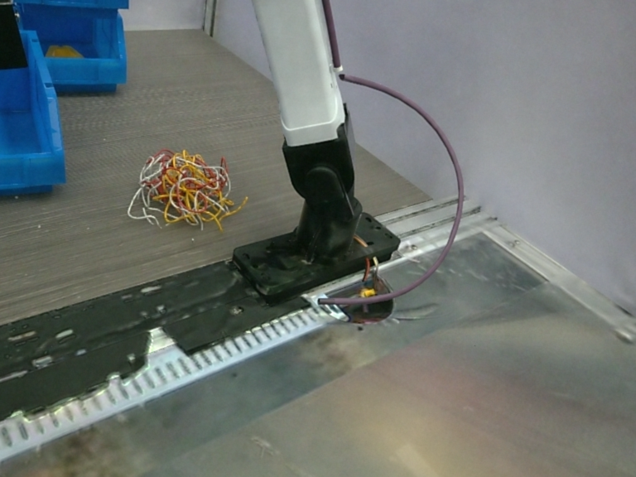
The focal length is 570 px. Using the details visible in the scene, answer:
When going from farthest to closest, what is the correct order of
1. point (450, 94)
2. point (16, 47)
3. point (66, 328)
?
point (450, 94) → point (16, 47) → point (66, 328)

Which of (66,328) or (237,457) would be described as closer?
(237,457)

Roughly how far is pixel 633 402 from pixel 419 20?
0.581m

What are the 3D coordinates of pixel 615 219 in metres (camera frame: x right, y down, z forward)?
(0.360, -0.023, 0.707)

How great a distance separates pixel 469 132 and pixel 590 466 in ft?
1.582

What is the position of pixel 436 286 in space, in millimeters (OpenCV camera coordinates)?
(135, 55, 659)

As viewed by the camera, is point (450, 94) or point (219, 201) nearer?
point (219, 201)

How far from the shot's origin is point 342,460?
45.1 cm

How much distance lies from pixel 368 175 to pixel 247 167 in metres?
0.181

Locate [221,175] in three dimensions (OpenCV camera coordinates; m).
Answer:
(-0.118, -0.076, 0.691)

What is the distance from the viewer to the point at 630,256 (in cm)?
70.5

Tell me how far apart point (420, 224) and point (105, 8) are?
0.544m

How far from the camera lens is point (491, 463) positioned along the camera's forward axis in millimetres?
481

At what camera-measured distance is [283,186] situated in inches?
30.35

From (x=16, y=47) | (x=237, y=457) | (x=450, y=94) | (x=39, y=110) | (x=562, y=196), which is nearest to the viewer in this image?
(x=237, y=457)

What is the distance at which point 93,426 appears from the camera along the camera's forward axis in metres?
0.426

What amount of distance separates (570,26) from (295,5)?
39.1cm

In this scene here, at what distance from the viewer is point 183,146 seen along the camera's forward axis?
80.2 centimetres

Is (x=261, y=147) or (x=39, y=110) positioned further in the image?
(x=261, y=147)

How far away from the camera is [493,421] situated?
517 mm

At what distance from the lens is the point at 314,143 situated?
1.757 feet

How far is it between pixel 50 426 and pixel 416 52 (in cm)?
71.0

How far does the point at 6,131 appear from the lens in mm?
729
